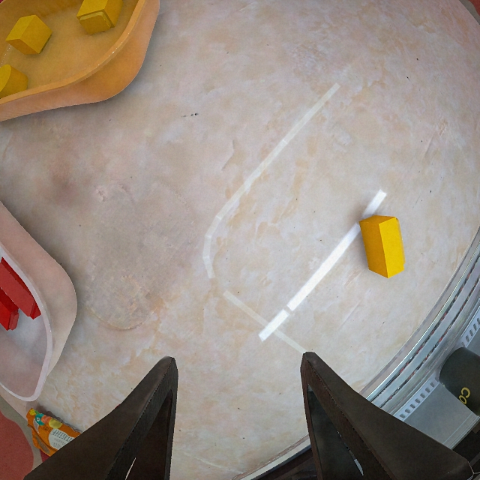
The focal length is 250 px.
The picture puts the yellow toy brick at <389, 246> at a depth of 0.174 metres.
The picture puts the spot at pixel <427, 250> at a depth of 0.212 metres.
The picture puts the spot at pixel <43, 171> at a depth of 0.177 metres.
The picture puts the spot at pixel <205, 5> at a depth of 0.165 metres.
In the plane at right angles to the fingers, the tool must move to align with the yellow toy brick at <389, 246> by 0.124 metres right and 0.012 metres up.
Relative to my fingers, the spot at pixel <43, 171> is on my left.
